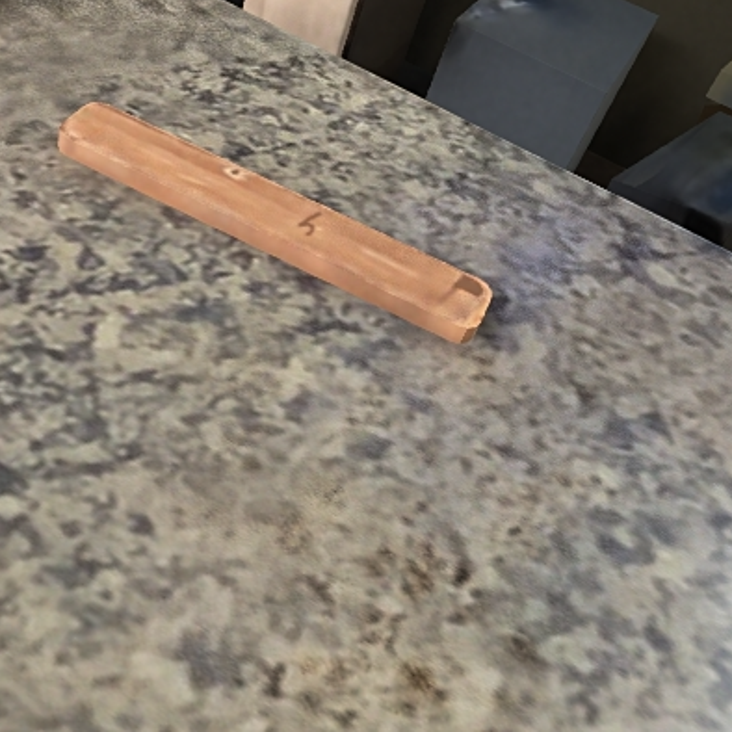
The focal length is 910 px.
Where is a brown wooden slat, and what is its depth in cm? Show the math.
Position in the image: (298, 242)
Endpoints: (63, 121), (482, 318)
Size in pixels = sqrt((482 - 63)^2 + (318 - 121)^2) = 463 px
Actual size: about 12.5 cm
Distance = focal length * actual size / size in pixels = 910 * 12.5 / 463 = 24.6 cm
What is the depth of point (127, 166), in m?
0.242
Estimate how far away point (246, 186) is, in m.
0.248
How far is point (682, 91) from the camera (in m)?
2.003
